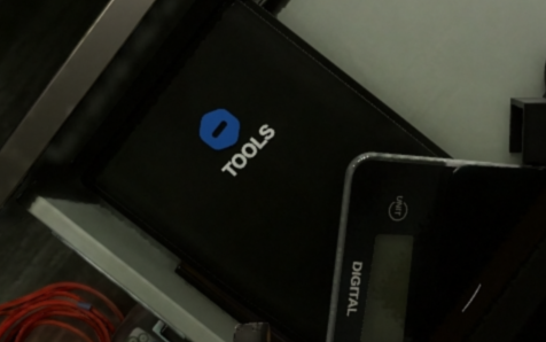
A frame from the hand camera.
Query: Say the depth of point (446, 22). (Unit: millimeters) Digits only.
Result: 416
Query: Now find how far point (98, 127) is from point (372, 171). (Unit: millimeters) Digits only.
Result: 166
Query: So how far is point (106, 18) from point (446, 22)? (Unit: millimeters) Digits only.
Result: 185
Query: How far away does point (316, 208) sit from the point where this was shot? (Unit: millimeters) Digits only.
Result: 411
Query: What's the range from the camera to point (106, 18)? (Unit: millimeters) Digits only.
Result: 359
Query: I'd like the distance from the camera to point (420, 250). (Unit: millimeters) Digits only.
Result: 401
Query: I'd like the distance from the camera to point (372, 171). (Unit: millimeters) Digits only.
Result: 392
